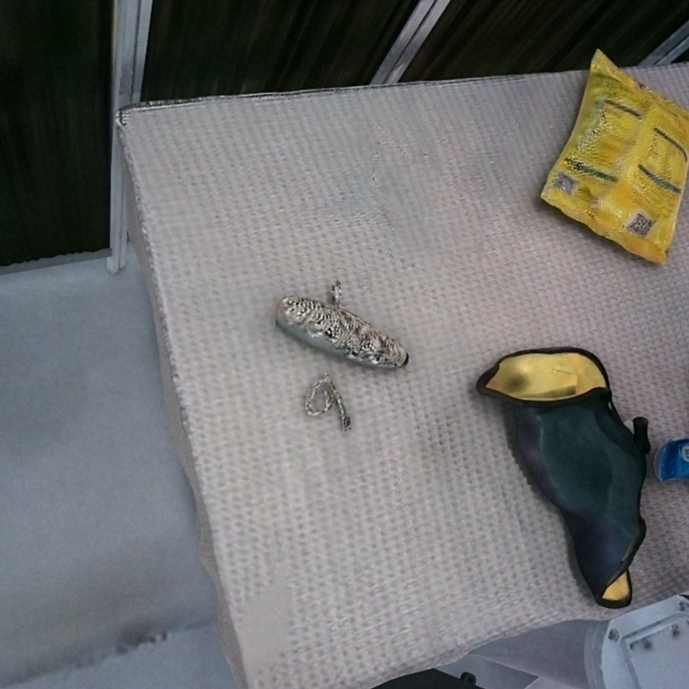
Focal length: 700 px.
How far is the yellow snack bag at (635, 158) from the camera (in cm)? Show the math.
True span: about 14.2 cm
Endpoints: (571, 135), (685, 177)
Apparent span = sqrt((685 - 571)^2 + (177 - 135)^2) = 121 px
Distance = focal length * true span / apparent span = 700 * 14.2 / 121 = 82.1 cm
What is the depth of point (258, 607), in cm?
61.3
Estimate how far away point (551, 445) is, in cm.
66.2
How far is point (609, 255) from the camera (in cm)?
81.1
